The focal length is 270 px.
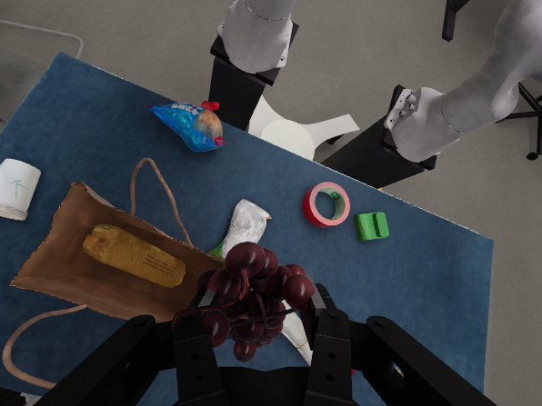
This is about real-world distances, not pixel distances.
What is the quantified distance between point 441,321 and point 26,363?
86.4cm

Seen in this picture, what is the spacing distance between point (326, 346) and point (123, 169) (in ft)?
1.828

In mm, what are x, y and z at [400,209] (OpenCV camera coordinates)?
(339, 16, 723)

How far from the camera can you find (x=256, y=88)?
695 mm

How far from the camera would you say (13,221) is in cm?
45.8

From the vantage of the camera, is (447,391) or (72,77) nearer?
(447,391)

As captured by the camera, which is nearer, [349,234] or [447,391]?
[447,391]

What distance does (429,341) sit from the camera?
0.665 m

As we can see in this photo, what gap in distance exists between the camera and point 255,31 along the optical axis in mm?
561

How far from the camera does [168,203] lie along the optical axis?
21.52 inches

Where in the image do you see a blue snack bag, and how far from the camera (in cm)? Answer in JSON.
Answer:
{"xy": [189, 116], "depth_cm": 50.2}

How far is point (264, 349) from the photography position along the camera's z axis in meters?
0.544

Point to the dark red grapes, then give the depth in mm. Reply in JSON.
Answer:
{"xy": [254, 326], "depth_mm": 159}

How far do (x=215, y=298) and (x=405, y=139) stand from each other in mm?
732

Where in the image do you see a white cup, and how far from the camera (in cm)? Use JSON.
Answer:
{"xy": [18, 192], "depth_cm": 42.6}

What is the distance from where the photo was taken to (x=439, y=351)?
2.189ft

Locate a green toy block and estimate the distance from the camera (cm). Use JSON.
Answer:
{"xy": [366, 224], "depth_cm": 64.9}

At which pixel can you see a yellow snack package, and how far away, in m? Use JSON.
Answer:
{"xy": [155, 265], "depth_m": 0.439}

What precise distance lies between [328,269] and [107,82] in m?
0.636

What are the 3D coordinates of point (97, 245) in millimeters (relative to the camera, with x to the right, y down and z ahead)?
(-241, 59, 363)

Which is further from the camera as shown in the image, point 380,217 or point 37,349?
point 380,217

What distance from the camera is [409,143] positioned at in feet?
2.348

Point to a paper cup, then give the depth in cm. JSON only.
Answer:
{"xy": [6, 214], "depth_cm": 45.4}
